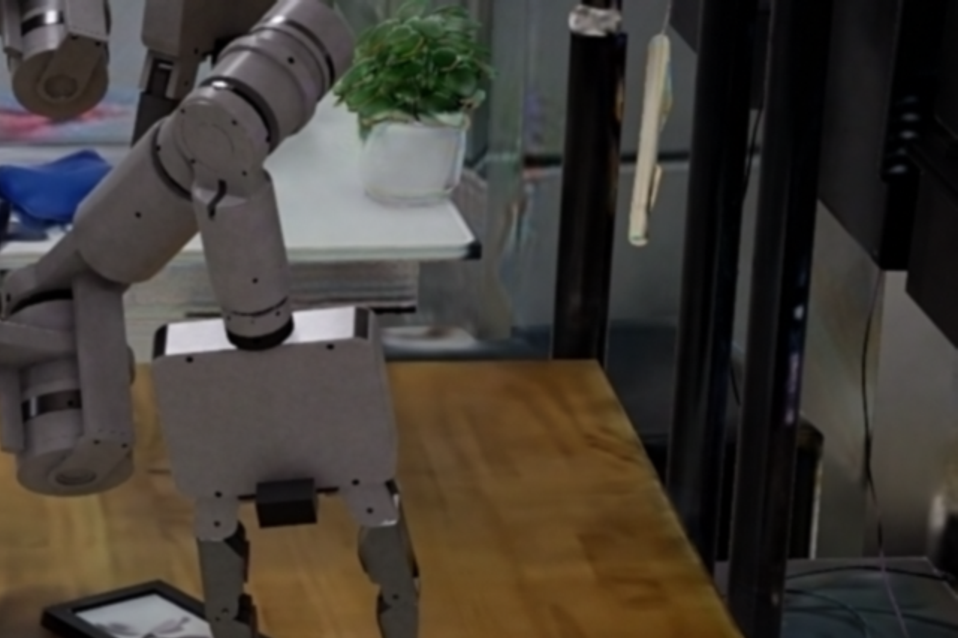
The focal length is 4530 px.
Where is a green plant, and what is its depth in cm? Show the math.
Location: (428, 116)
Edge pixels: (373, 195), (443, 6)
Size in pixels = sqrt((443 - 373)^2 + (195 - 6)^2) = 202 px
Real size: about 20.6 cm
Depth = focal length * real size / size in pixels = 4530 * 20.6 / 202 = 462.0 cm
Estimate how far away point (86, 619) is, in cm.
356.7
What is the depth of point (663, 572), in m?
3.716
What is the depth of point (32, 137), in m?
4.766
